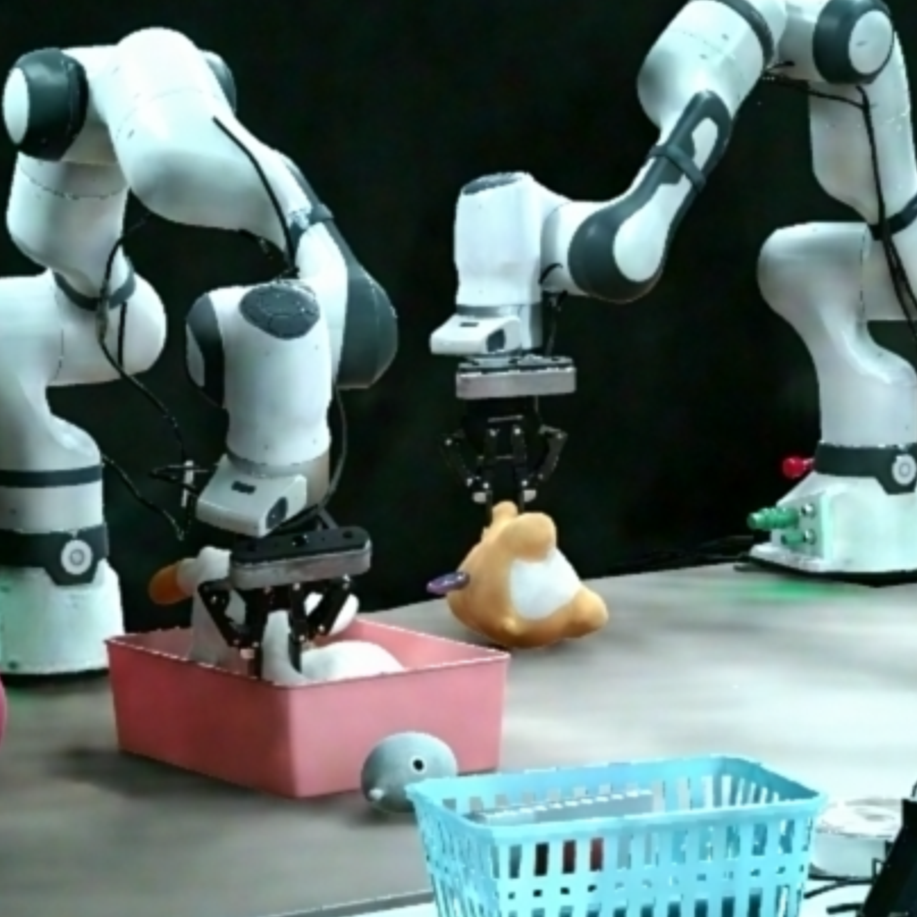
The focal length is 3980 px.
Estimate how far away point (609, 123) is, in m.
4.54
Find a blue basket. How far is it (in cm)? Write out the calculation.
Pixel: (725, 822)
Edge pixels: (431, 883), (812, 850)
Apparent size = sqrt((812 - 431)^2 + (883 - 850)^2) = 382 px
Actual size: about 27.5 cm
Depth = focal length * actual size / apparent size = 3980 * 27.5 / 382 = 286.5 cm
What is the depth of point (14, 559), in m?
3.94
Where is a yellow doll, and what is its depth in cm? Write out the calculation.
Pixel: (518, 595)
Edge pixels: (478, 543), (575, 639)
Apparent size = sqrt((575 - 478)^2 + (639 - 543)^2) = 136 px
Actual size: about 14.2 cm
Depth = focal length * actual size / apparent size = 3980 * 14.2 / 136 = 415.6 cm
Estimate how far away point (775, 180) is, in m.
4.67
